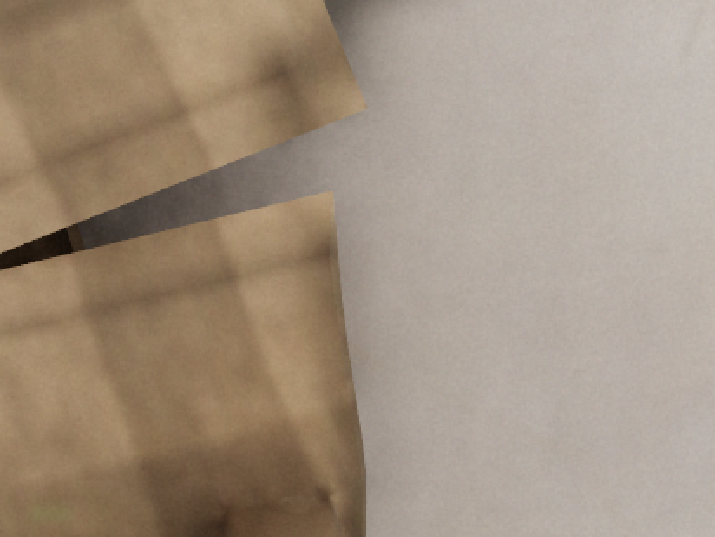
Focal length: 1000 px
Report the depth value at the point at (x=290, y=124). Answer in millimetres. about 96 mm
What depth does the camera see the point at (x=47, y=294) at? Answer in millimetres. about 92 mm
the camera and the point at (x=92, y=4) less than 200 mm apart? yes
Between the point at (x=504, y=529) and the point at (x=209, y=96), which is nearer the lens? the point at (x=209, y=96)
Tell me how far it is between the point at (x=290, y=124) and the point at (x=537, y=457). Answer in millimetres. about 68 mm
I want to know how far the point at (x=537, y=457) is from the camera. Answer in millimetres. about 141 mm
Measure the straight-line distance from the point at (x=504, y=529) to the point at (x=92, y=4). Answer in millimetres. about 95 mm
